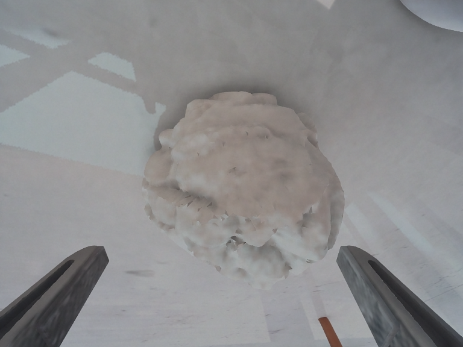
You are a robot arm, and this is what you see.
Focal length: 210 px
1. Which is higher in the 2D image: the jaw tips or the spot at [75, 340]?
the jaw tips
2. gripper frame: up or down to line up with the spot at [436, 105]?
up
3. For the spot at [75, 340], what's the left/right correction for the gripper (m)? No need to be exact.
0.25 metres left
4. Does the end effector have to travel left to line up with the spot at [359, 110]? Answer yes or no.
no
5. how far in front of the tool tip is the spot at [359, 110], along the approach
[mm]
roughly 87 millimetres
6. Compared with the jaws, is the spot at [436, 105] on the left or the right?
right
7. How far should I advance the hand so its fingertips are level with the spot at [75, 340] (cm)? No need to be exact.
roughly 12 centimetres
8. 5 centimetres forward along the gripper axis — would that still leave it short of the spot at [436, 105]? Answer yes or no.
yes
